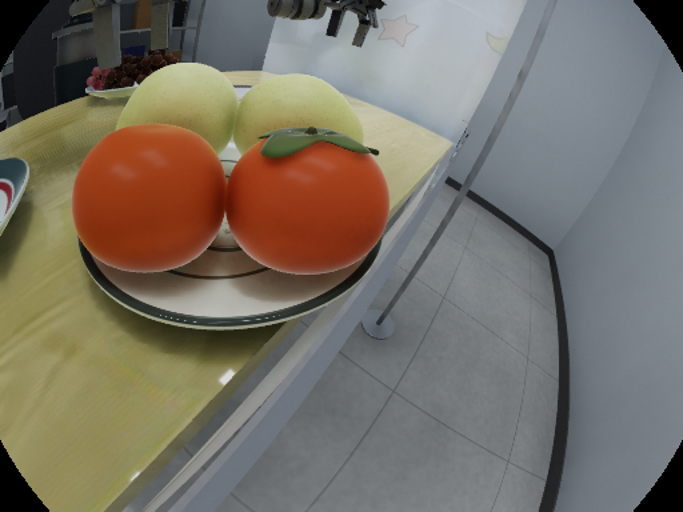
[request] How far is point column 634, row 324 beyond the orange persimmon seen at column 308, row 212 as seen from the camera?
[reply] 23.2 inches
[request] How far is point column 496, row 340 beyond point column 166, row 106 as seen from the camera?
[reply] 41.1 inches
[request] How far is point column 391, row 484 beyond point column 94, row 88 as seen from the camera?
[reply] 13.5 inches
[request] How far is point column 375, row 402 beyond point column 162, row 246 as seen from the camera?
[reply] 28.4 inches
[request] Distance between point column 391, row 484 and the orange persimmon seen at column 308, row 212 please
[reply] 35.0 inches
